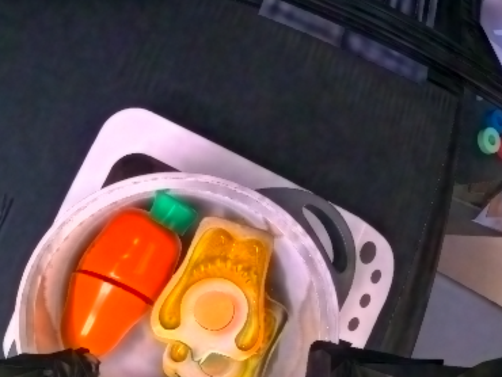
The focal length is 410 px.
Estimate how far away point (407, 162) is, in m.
0.25
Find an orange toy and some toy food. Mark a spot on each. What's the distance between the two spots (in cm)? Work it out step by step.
Orange toy: at (95, 318), depth ≈ 14.8 cm
Toy food: at (227, 258), depth ≈ 16.2 cm
Offset in the image plane ≈ 5.6 cm
Depth offset = 16.2 - 14.8 = 1.4 cm
Total distance = sqrt(offset in the image plane^2 + depth offset^2) = sqrt(5.6^2 + 1.4^2) = 5.8 cm
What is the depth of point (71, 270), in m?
0.18
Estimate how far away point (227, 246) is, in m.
0.16
